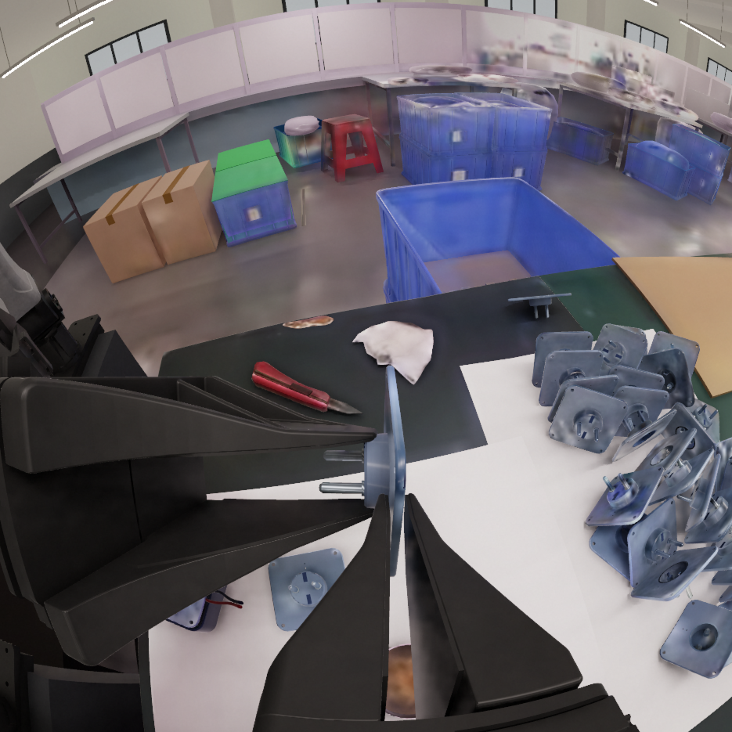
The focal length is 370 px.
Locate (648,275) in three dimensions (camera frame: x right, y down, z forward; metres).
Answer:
(0.475, -0.151, 0.492)

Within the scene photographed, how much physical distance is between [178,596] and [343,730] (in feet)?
0.24

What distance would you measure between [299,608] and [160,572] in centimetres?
21.6

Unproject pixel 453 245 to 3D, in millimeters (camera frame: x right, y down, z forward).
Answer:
(277, -380, 1119)

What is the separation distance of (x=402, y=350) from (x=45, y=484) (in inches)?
15.21

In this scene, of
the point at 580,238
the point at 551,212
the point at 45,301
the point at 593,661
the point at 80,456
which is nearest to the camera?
the point at 80,456

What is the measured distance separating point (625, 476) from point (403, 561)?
218 mm

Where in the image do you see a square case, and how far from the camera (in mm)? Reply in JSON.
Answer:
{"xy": [215, 598], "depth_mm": 245}

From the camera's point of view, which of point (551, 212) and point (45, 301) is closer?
point (45, 301)

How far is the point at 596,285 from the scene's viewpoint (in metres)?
0.49

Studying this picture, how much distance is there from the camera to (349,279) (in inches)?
69.61

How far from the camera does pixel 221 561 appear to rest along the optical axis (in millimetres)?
99

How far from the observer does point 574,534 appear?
271mm

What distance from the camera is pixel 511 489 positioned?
1.011 feet

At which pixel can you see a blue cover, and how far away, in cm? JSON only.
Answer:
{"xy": [654, 535], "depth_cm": 22.5}

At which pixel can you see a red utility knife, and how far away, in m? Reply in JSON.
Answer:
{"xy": [271, 381], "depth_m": 0.405}

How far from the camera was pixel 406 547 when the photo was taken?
0.11 m

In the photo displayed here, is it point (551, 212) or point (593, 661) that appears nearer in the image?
point (593, 661)

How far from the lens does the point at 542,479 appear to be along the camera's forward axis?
1.019 feet

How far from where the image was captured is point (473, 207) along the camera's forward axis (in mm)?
1033
